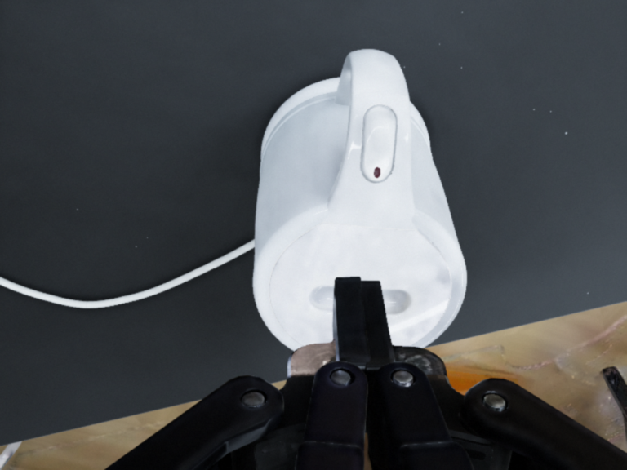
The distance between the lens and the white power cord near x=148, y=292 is 558 mm.
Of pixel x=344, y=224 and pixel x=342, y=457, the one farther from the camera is pixel x=344, y=224.
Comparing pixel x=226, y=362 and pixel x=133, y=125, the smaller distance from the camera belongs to pixel x=133, y=125.
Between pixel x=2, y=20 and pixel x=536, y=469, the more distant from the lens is pixel x=2, y=20.
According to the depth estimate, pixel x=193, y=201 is 509 mm from the camera.
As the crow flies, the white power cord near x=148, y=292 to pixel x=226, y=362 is 120 mm.
